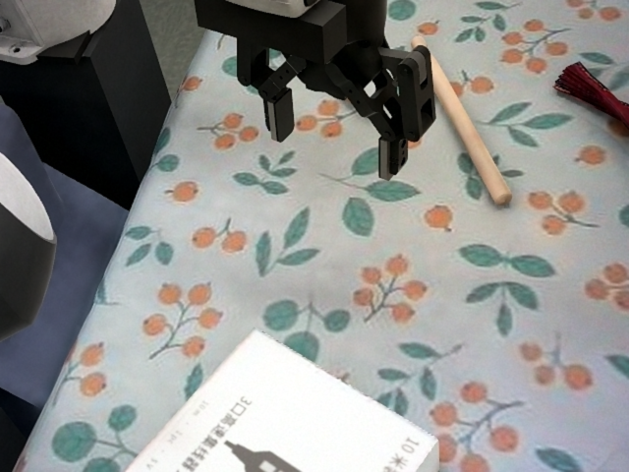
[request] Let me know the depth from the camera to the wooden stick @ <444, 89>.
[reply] around 882 mm
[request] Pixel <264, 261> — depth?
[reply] around 797 mm
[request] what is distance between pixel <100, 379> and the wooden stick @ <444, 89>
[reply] around 419 mm
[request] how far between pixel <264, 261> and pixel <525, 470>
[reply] around 282 mm
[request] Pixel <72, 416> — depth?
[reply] around 722 mm
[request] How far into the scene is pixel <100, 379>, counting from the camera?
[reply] around 740 mm
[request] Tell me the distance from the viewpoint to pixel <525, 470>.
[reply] around 650 mm
